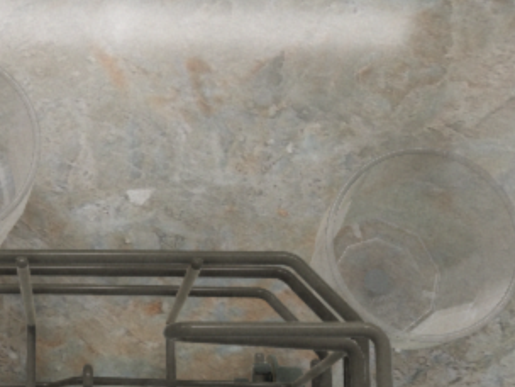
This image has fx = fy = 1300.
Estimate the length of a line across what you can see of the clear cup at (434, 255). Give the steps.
Physical span ~ 8.3 cm
Edge pixels: (352, 173), (496, 317)
Span in the image = sqrt((496 - 352)**2 + (317 - 173)**2) = 204 px
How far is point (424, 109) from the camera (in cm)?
65.1
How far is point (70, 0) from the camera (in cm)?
65.5
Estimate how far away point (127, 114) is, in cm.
64.3
